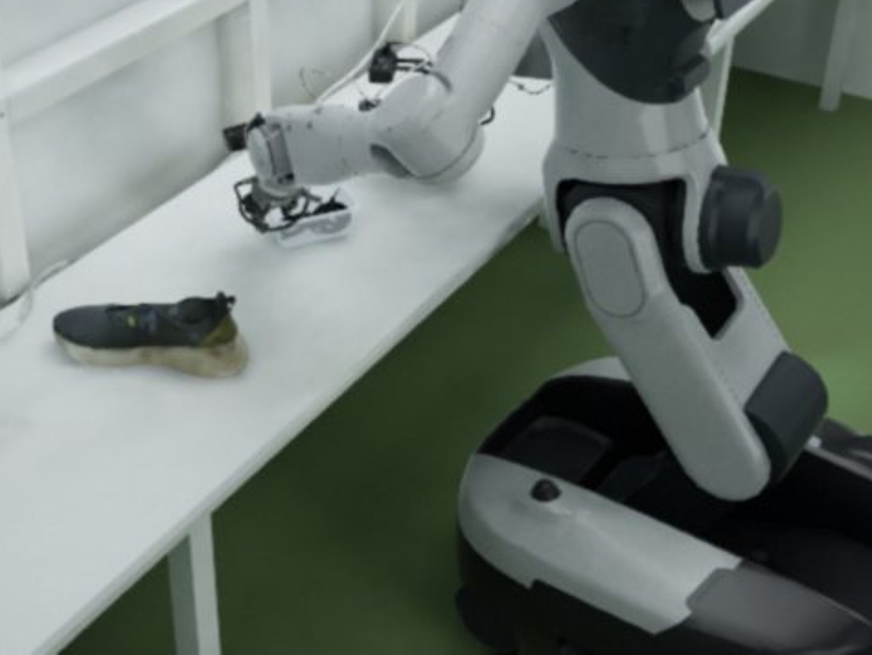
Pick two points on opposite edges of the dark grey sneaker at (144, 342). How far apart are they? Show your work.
Actual size ~ 24.9 cm
Endpoints: (66, 351), (240, 333)
Size in pixels = sqrt((240 - 66)**2 + (351 - 333)**2) = 175 px
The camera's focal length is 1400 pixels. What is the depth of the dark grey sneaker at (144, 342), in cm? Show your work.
Distance from the camera = focal length * actual size / size in pixels = 1400 * 24.9 / 175 = 199.2 cm
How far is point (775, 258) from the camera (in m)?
3.452
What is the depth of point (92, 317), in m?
1.938
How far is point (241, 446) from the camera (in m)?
1.785
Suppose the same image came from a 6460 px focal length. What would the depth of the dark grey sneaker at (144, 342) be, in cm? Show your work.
Distance from the camera = focal length * actual size / size in pixels = 6460 * 24.9 / 175 = 919.2 cm
